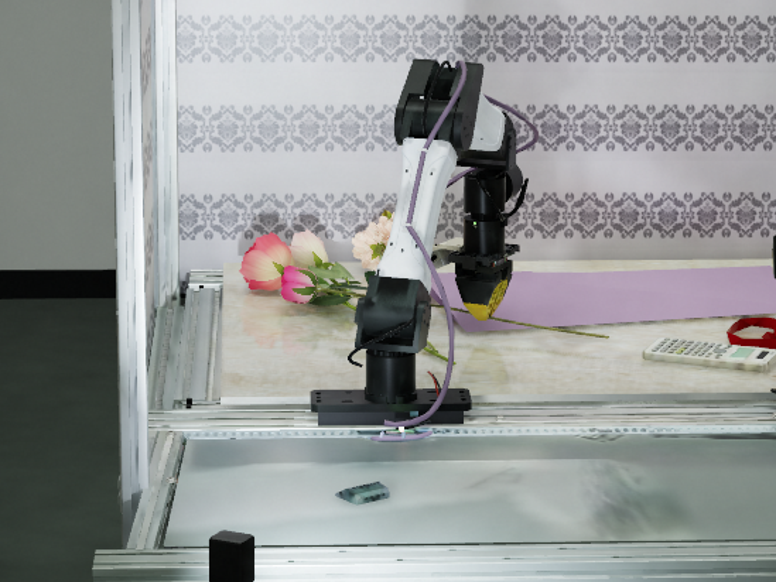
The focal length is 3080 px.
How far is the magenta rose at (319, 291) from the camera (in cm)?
433.8
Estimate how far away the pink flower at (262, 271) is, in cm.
456.5
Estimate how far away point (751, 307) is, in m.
4.384
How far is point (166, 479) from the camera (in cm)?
358.1
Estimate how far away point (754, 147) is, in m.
4.639
